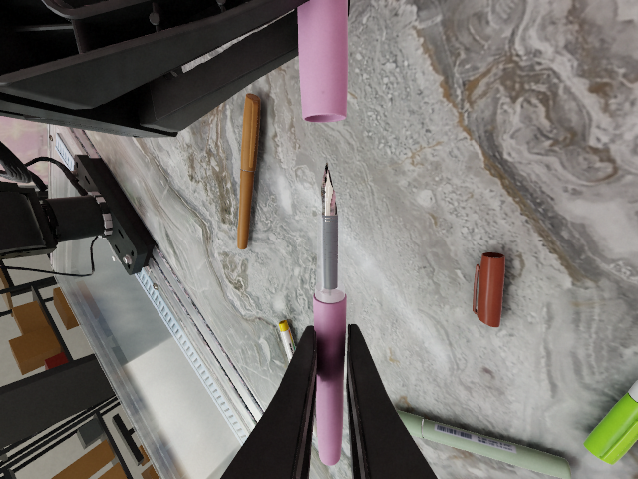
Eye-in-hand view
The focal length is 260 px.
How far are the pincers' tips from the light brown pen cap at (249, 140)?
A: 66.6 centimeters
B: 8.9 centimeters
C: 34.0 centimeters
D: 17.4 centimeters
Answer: D
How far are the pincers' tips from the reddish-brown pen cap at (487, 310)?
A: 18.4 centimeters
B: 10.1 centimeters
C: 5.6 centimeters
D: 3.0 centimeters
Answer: B
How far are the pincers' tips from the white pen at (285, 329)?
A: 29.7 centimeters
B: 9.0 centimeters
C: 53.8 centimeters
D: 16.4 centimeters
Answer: D
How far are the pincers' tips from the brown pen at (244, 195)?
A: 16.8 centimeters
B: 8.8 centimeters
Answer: A
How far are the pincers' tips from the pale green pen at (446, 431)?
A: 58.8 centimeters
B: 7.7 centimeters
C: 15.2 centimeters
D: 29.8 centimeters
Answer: C
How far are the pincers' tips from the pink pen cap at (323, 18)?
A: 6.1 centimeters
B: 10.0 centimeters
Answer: B
